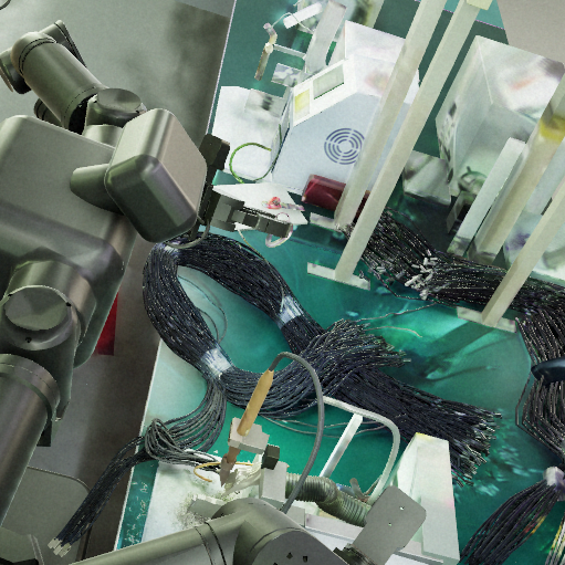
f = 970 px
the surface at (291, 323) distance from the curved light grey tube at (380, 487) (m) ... 0.47
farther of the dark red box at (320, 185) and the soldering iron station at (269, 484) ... dark red box
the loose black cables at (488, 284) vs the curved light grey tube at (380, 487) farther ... loose black cables
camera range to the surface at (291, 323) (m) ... 1.80
